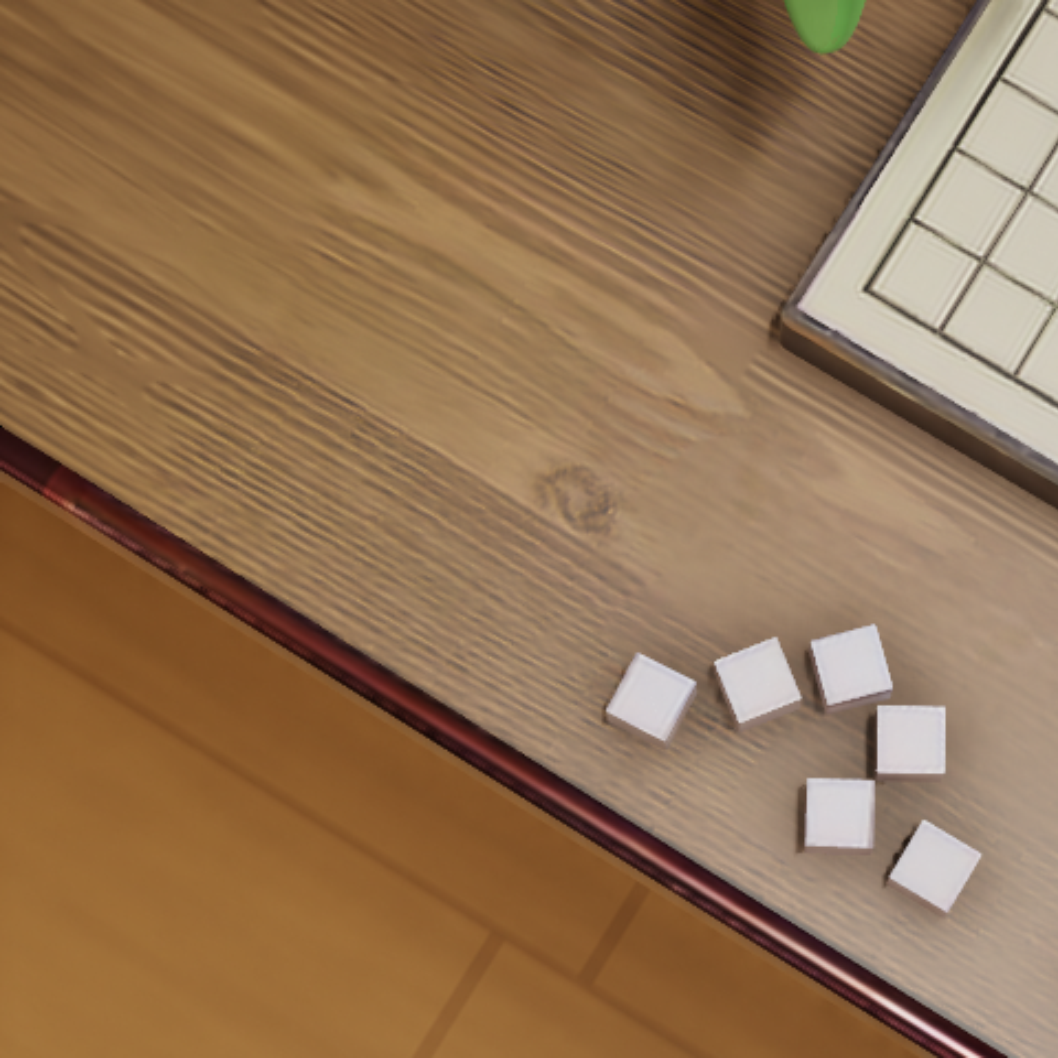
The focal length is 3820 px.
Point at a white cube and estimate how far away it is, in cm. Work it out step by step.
Pixel: (653, 693)
Endpoints: (634, 733), (668, 668)
Apparent size = √((668 − 634)² + (733 − 668)²) = 73 px
Actual size ≈ 1.2 cm
Distance from the camera = focal length × actual size / apparent size = 3820 × 1.2 / 73 = 62.8 cm
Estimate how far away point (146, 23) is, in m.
0.639
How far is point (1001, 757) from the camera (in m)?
0.614
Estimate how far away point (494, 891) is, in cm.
136.1
